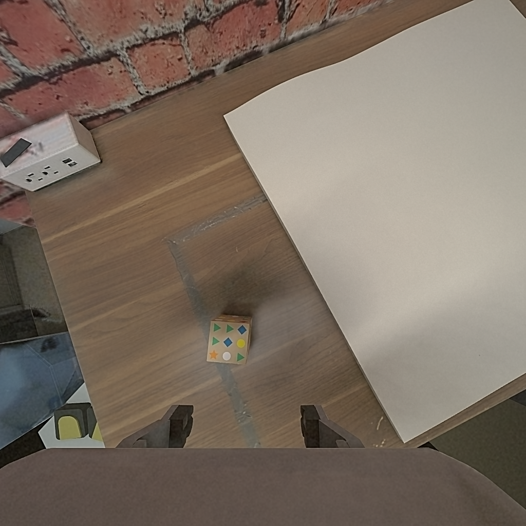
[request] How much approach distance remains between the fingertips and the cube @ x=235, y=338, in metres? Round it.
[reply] about 0.11 metres
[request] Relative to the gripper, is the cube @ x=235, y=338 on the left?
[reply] yes
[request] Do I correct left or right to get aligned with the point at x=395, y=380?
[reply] right
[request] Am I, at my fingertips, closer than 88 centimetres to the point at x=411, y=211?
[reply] yes
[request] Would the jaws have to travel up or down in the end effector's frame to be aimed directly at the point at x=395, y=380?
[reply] down
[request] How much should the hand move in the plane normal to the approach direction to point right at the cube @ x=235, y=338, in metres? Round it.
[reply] left 0.03 metres; up 0.02 metres
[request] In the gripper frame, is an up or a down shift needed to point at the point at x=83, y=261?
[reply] up
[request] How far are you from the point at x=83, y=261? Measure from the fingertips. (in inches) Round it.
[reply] about 15 inches
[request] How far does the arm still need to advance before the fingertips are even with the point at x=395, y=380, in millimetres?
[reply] about 150 millimetres
